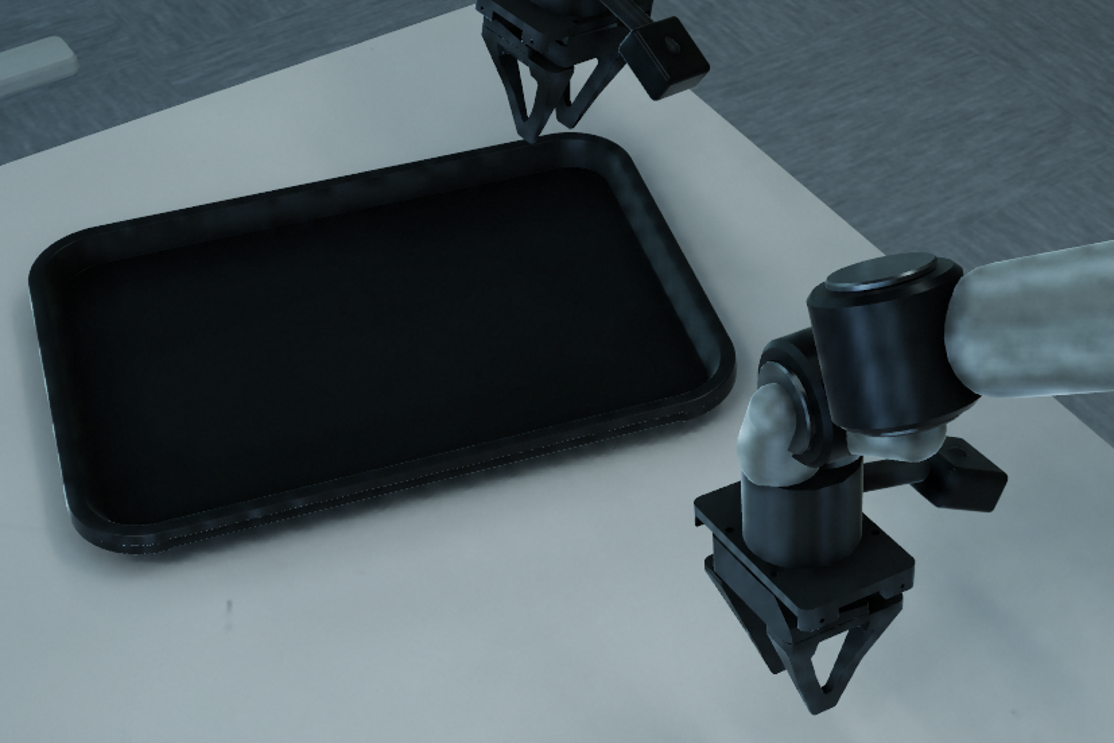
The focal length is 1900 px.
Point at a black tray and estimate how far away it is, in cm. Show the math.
Position in the image: (167, 358)
Edges: (48, 404), (680, 247)
Size in the image = √((680 - 48)² + (404 - 247)²) = 651 px
Real size ≈ 41.6 cm
Distance = focal length · real size / size in the image = 1900 · 41.6 / 651 = 121.4 cm
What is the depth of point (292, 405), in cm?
119.6
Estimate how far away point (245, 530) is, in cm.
113.7
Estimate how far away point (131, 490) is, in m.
1.143
